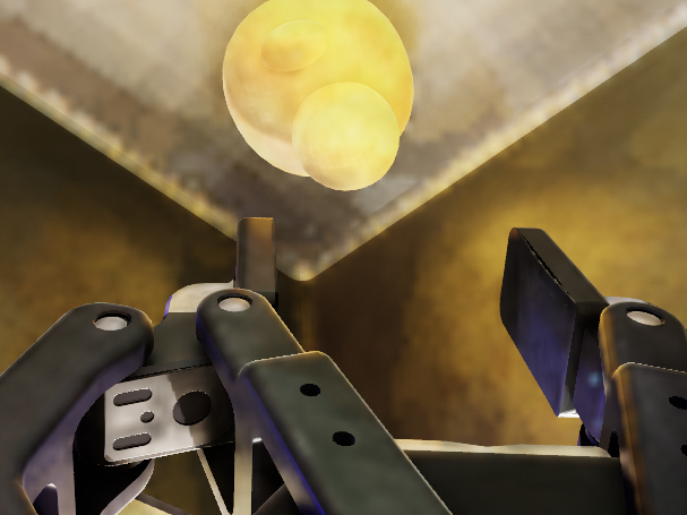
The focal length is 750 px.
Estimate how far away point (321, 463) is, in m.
0.076
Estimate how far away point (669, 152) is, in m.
0.247
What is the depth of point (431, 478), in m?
0.084
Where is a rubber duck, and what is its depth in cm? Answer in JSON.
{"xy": [331, 96], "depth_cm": 23.8}
